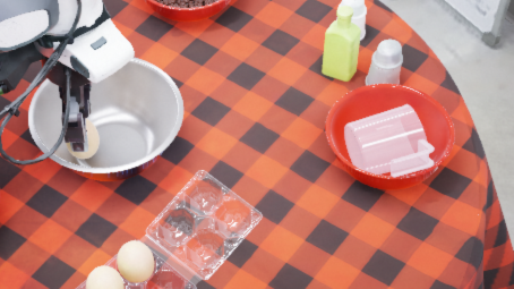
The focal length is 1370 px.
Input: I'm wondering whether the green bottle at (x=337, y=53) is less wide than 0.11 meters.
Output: yes
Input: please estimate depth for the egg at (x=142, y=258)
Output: Looks like 1.63 meters.
